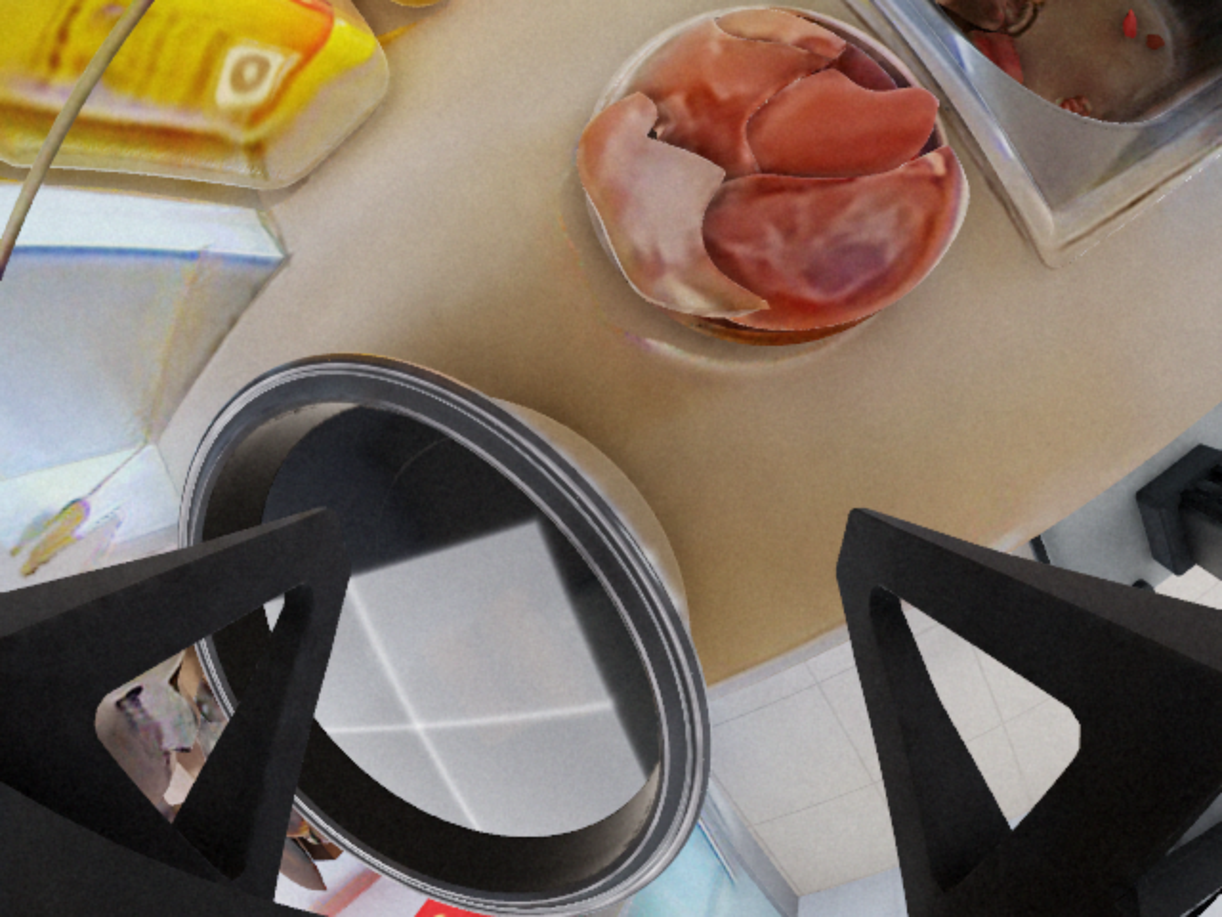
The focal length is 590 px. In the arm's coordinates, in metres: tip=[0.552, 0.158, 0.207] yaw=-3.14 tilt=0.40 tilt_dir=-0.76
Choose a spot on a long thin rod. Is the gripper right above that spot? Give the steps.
Long thin rod: at (69, 117)
Where the gripper would land: (716, 418)
Error right in the image ≈ -0.143 m
Error up in the image ≈ 0.106 m
Image right, in the arm's axes = (cos(yaw), sin(yaw)) = (cos(-3.14), sin(-3.14)) = (-1.000, -0.002)
Image up, in the arm's axes = (-sin(yaw), cos(yaw)) = (0.002, -1.000)
Move = error right × image right + error up × image up = -0.143 × (-1.000, -0.002) + 0.106 × (0.002, -1.000) = (0.143, -0.106) m
Goal = tip + move = (0.552, 0.158) + (0.143, -0.106) = (0.695, 0.052) m
Length of the move = √(0.143² + (-0.106)²) = 0.178 m
Lined up (within 0.02 m)? 0.178 ≥ 0.02, so no
